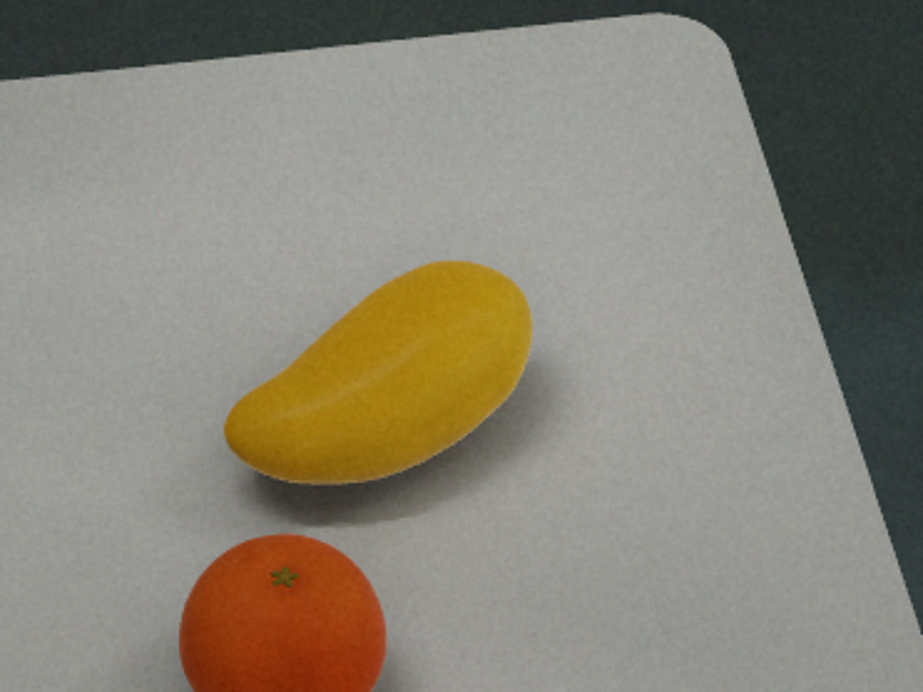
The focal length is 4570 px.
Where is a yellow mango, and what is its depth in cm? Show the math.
Location: (374, 416)
Edges: (278, 477), (517, 284)
Size in pixels = √((517 - 278)² + (477 - 284)²) = 307 px
Physical size ≈ 12.3 cm
Depth = focal length × physical size / size in pixels = 4570 × 12.3 / 307 = 183.1 cm
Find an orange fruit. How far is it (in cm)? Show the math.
Location: (247, 633)
Edges: (179, 633), (384, 633)
Size in pixels = 384 - 179 = 205 px
Physical size ≈ 7.5 cm
Depth = focal length × physical size / size in pixels = 4570 × 7.5 / 205 = 167.2 cm
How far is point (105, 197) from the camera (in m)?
1.895
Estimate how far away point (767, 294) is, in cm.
185.4
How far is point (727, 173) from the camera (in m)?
1.905
